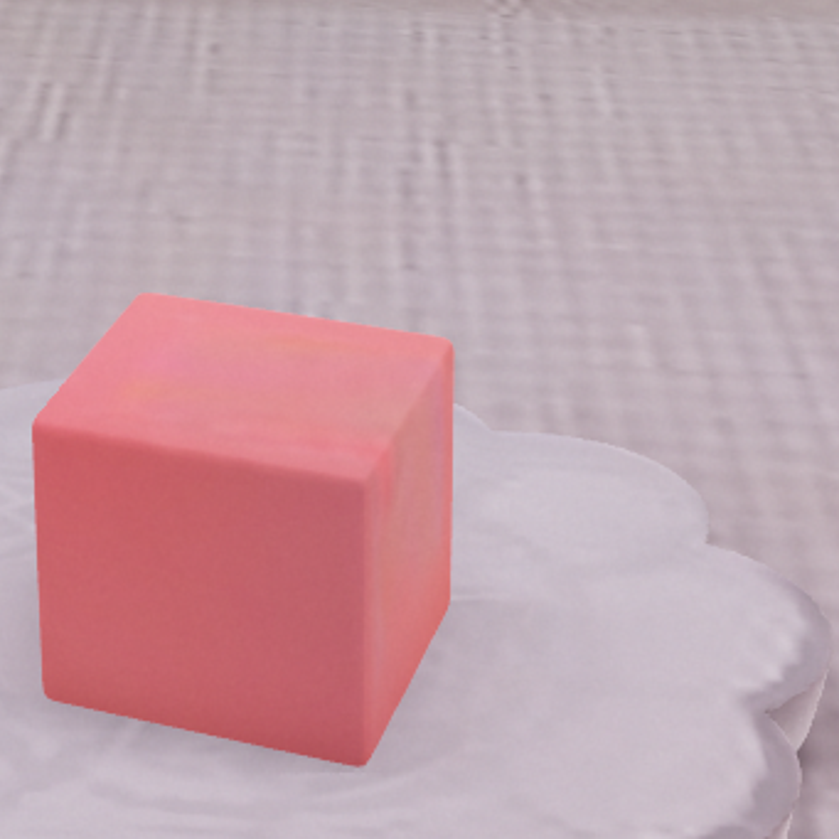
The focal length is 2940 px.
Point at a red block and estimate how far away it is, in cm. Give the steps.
Location: (205, 601)
Edges: (207, 735), (271, 310)
Apparent size = √((271 - 207)² + (735 - 310)²) = 430 px
Real size ≈ 6.5 cm
Depth = focal length × real size / apparent size = 2940 × 6.5 / 430 = 44.4 cm
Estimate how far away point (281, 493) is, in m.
0.394
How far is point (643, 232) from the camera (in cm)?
63.4
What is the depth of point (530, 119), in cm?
70.5
